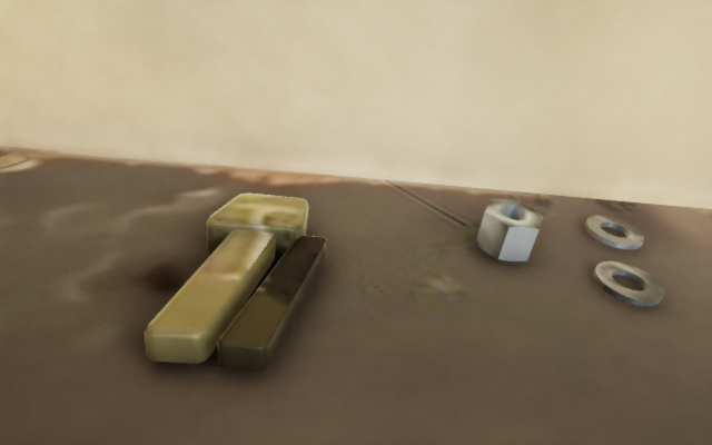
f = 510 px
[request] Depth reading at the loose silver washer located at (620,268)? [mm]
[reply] 186 mm.
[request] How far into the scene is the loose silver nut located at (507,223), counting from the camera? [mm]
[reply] 177 mm.
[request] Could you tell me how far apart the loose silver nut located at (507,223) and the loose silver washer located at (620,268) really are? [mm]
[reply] 48 mm.
